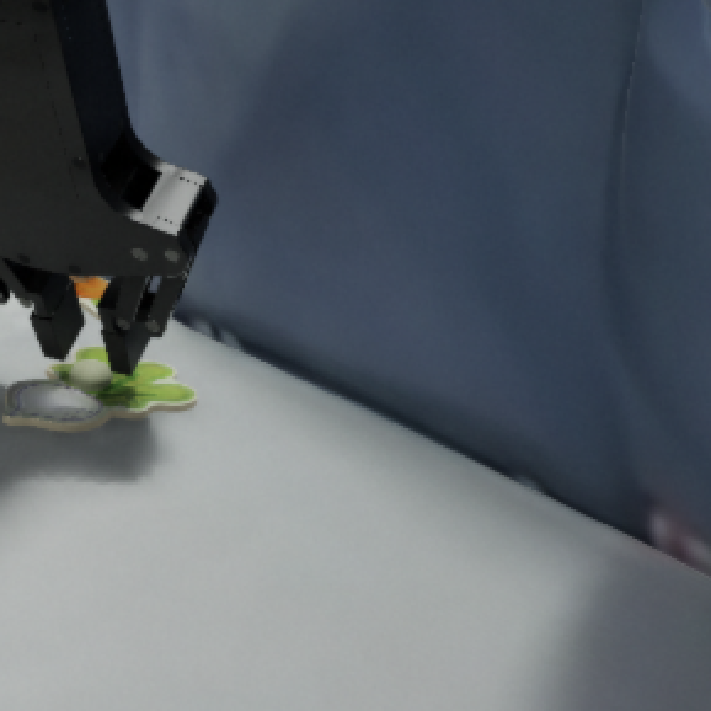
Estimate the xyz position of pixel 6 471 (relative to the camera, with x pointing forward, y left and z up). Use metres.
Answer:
(0.293, 0.099, -0.033)

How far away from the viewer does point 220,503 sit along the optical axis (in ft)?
0.969

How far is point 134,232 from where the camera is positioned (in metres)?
0.274

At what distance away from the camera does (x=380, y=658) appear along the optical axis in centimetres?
24.2

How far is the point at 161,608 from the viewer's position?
24.5cm

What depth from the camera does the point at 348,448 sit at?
0.341 metres

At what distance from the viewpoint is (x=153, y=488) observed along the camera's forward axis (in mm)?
297

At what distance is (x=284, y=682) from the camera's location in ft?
0.749

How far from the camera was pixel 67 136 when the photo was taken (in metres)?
0.252

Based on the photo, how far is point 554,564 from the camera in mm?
294

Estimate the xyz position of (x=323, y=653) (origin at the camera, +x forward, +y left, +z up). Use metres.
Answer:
(0.240, 0.008, -0.067)
